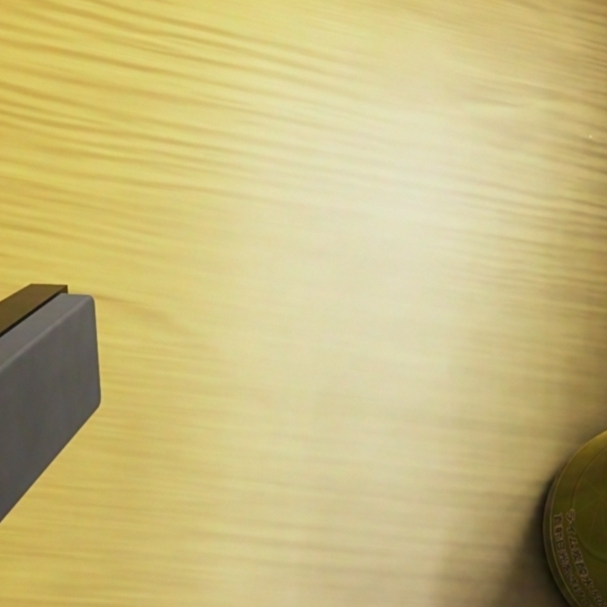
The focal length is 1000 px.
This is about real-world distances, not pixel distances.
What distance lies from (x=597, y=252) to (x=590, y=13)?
0.10m

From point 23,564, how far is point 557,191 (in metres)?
0.20

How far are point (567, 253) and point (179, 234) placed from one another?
12.5 cm

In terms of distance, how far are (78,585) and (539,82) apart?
0.728 ft

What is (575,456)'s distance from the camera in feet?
0.94

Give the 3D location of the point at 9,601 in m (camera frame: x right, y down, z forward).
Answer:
(-0.073, 0.074, 0.249)

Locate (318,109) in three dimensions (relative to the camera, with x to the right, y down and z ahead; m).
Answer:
(0.005, -0.061, 0.321)

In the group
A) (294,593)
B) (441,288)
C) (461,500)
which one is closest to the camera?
(294,593)

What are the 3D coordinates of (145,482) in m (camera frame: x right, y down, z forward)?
(-0.042, 0.047, 0.267)

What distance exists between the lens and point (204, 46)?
1.048ft

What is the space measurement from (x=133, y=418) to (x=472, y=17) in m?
0.18

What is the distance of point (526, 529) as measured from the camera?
28.6 centimetres

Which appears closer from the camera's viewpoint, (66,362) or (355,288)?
(66,362)

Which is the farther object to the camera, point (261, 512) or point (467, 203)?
point (467, 203)

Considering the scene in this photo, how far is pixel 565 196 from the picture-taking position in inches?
13.07

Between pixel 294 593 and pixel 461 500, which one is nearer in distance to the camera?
pixel 294 593

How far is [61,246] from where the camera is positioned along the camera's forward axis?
28.6cm

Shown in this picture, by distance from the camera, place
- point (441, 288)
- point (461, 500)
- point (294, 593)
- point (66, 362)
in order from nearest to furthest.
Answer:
1. point (66, 362)
2. point (294, 593)
3. point (461, 500)
4. point (441, 288)

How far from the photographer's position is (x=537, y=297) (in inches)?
12.42

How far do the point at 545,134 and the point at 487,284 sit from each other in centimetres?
6.2

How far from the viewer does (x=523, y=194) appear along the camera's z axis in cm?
32.8

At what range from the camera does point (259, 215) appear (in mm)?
303

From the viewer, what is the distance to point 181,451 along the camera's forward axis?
10.72 inches
